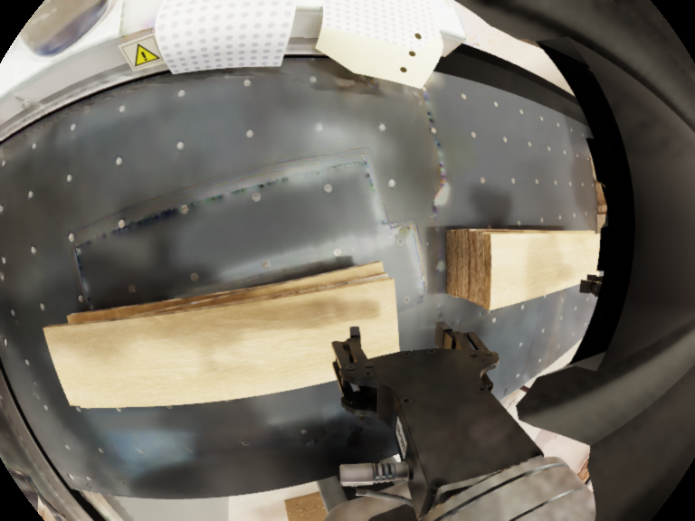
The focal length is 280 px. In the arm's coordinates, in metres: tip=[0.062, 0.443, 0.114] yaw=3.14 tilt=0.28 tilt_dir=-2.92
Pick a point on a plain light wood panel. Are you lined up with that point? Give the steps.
Plain light wood panel: pixel (263, 334)
Going straight down, the gripper lands at: (371, 318)
Error right in the image ≈ -0.100 m
Error up in the image ≈ -0.005 m
Image right, in the arm's axes = (cos(yaw), sin(yaw)) = (cos(3.14), sin(3.14)) = (-1.000, 0.002)
Image up, in the arm's axes = (-sin(yaw), cos(yaw)) = (-0.002, -1.000)
Move = error right * image right + error up * image up = -0.100 * (-1.000, 0.002) + (-0.005) * (-0.002, -1.000) = (0.100, 0.005) m
Target = tip + move = (0.062, 0.443) + (0.100, 0.005) = (0.162, 0.448) m
Distance to move = sqrt(0.100^2 + 0.005^2) = 0.100 m
Lined up (within 0.02 m)? 0.100 >= 0.02, so no
